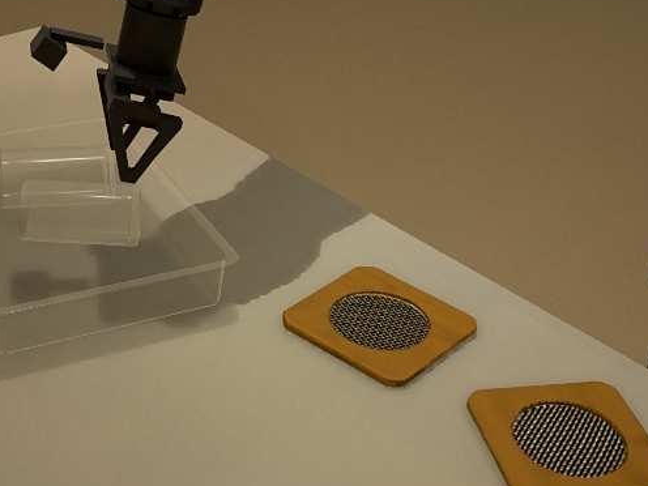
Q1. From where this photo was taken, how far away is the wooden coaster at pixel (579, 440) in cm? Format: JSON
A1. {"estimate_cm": 100.4}

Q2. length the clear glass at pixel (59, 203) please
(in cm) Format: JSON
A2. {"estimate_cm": 12.1}

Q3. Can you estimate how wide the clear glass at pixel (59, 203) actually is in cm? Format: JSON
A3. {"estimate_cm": 6.1}

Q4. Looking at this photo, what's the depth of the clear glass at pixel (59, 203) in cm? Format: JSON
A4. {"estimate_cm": 115.6}

